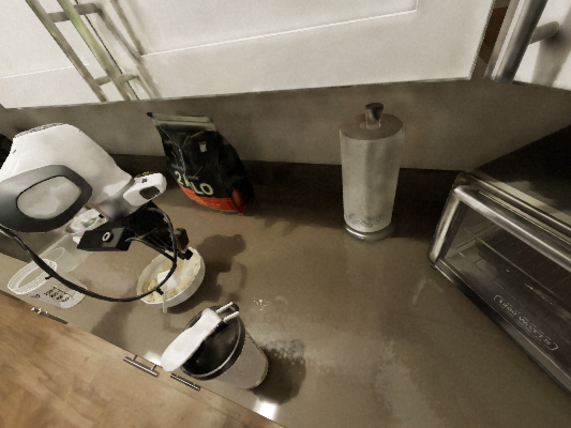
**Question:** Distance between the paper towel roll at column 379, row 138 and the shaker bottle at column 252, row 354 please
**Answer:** The estimated distance from the shaker bottle at column 252, row 354 to the paper towel roll at column 379, row 138 is 44.5 cm.

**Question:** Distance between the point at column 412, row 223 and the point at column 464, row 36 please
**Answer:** The estimated distance from the point at column 464, row 36 to the point at column 412, row 223 is 51.7 cm.

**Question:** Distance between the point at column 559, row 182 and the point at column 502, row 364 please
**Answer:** The estimated distance from the point at column 502, row 364 to the point at column 559, row 182 is 32.3 cm.

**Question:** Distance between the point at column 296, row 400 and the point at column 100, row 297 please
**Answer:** The estimated distance from the point at column 100, row 297 to the point at column 296, row 400 is 39.7 cm.

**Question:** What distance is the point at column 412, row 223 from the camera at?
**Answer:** The distance from the camera to the point at column 412, row 223 is 62.5 cm.

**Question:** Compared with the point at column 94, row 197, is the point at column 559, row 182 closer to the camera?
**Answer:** yes

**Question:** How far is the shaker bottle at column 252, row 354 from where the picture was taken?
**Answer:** The shaker bottle at column 252, row 354 lies at roughly 38.3 cm from the camera.

